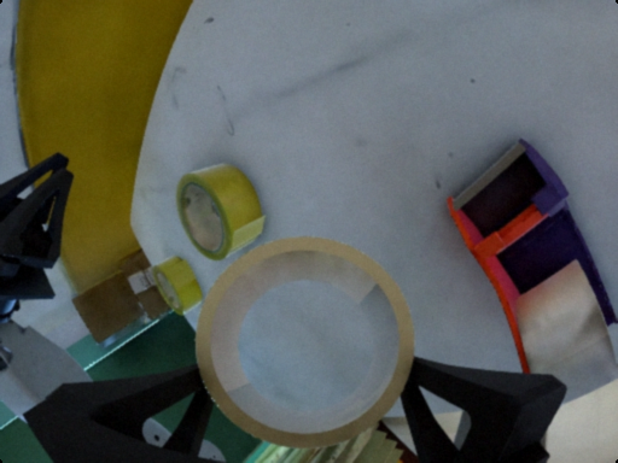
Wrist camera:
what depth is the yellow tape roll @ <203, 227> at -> 0.313 meters
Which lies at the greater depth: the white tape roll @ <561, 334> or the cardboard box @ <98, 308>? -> the cardboard box
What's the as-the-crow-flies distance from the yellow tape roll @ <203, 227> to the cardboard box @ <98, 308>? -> 0.908 meters
